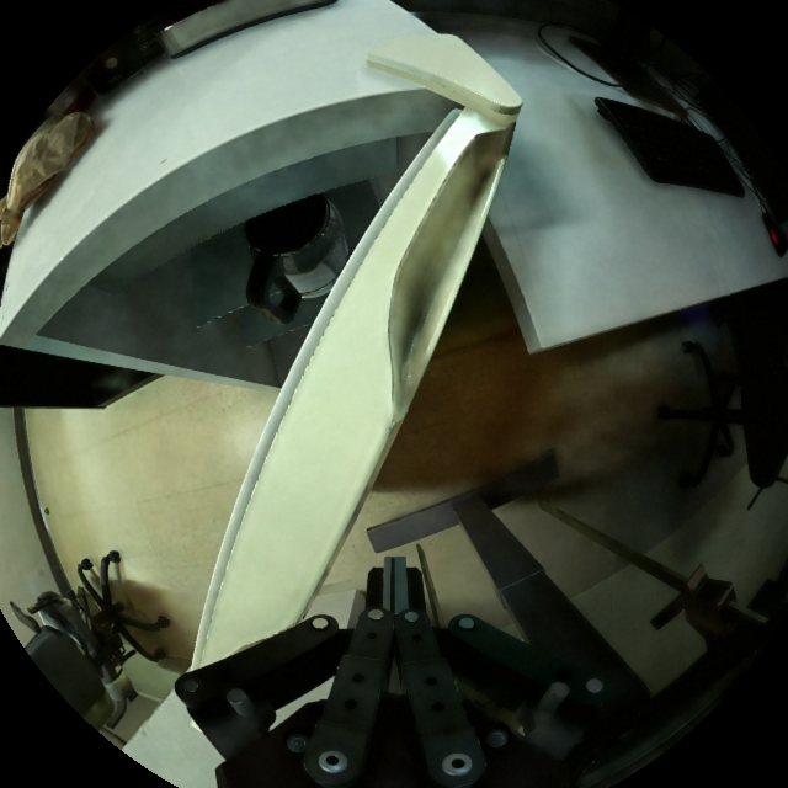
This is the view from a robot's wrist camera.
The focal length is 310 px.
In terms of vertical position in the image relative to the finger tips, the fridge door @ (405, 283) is further up.
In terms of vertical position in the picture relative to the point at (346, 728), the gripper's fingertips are further up.
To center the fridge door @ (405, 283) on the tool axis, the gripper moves 0.5 cm right and 13.1 cm up.
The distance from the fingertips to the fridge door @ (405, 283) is 13.2 cm.
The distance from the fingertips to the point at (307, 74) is 29.7 cm.
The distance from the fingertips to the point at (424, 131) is 26.1 cm.
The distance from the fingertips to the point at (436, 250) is 15.7 cm.
